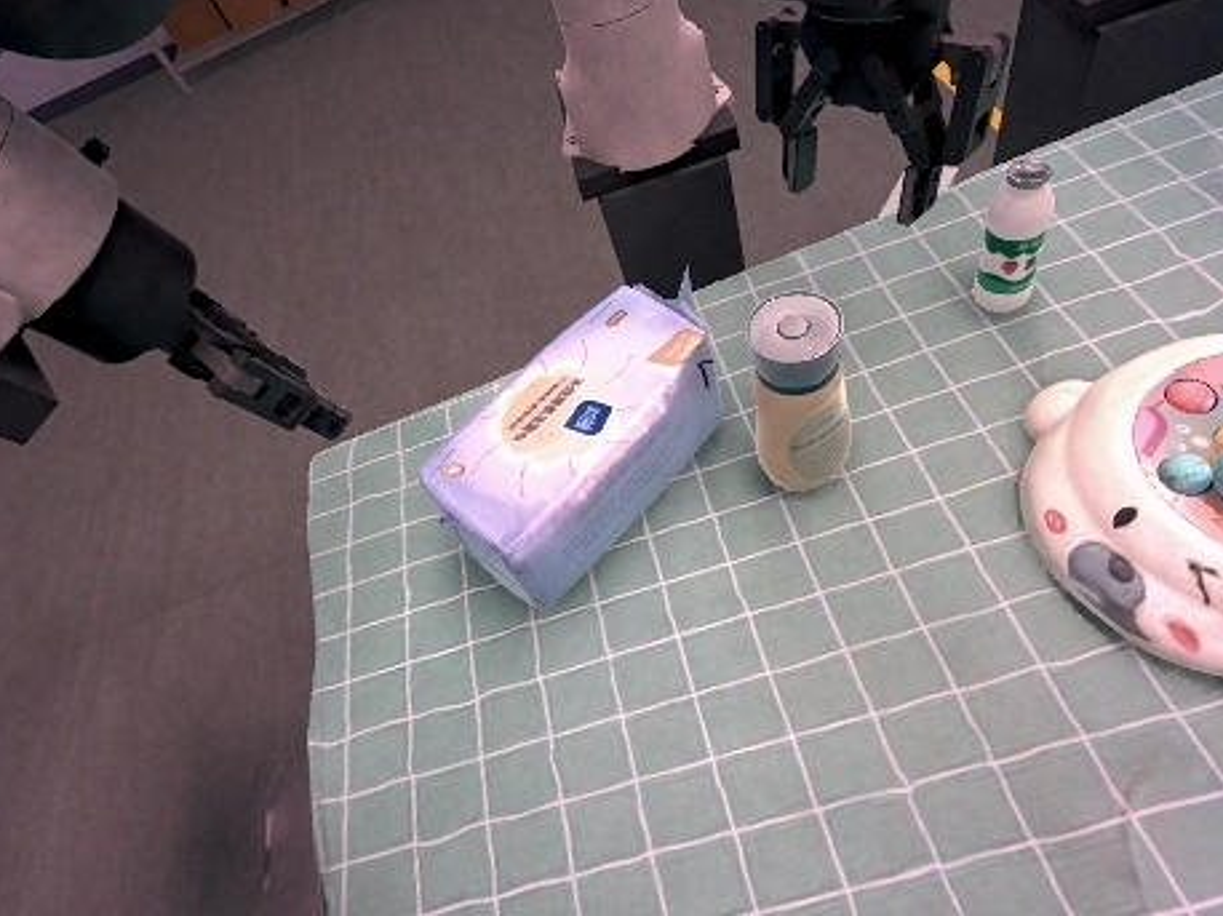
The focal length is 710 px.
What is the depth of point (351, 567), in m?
0.575
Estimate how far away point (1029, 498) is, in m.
0.432
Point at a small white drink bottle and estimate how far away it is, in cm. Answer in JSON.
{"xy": [1008, 209], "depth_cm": 46.4}
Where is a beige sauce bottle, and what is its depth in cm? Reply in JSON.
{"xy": [818, 420], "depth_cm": 43.5}
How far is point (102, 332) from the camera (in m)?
0.336
